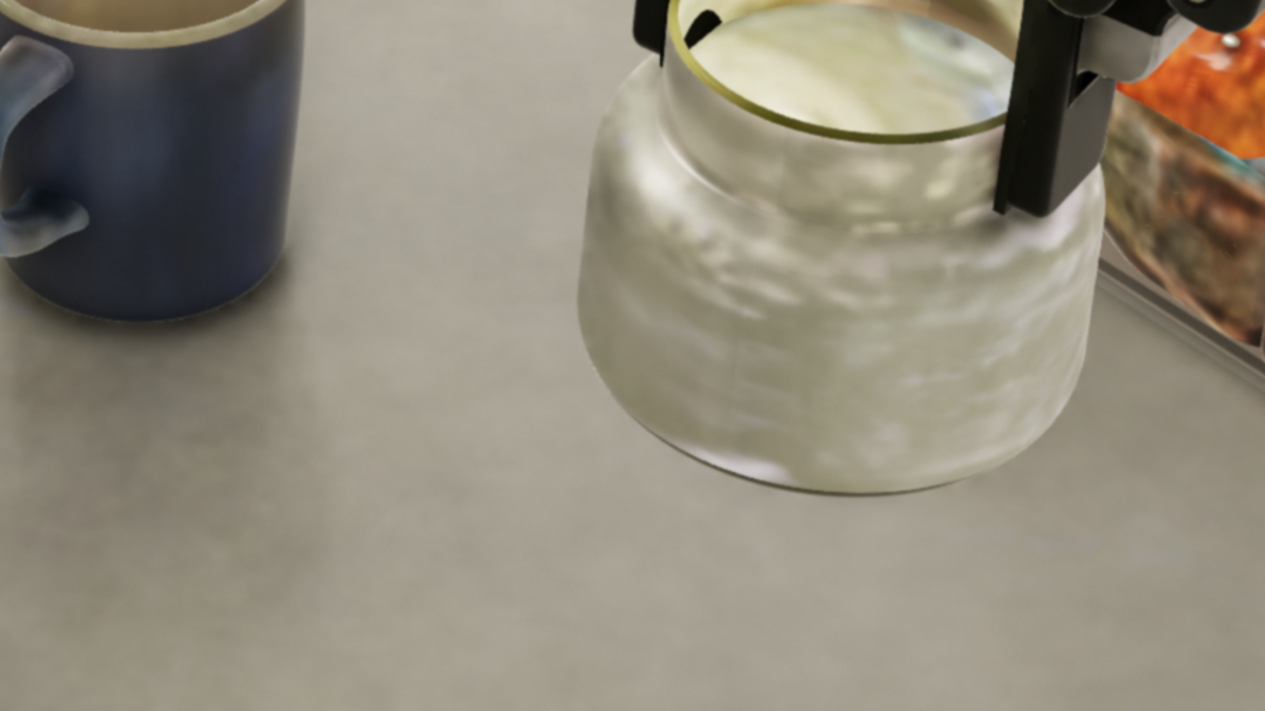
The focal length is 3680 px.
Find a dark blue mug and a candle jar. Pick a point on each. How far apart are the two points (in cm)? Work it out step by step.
Dark blue mug: pixel (82, 164), depth ≈ 65.4 cm
Candle jar: pixel (852, 349), depth ≈ 53.2 cm
Offset in the image plane ≈ 13.1 cm
Depth offset = 65.4 - 53.2 = 12.2 cm
Total distance = √(offset in the image plane² + depth offset²) = √(13.1² + 12.2²) = 17.9 cm
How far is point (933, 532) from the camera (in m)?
0.645
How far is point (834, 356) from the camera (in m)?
0.533
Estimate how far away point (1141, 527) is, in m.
0.649
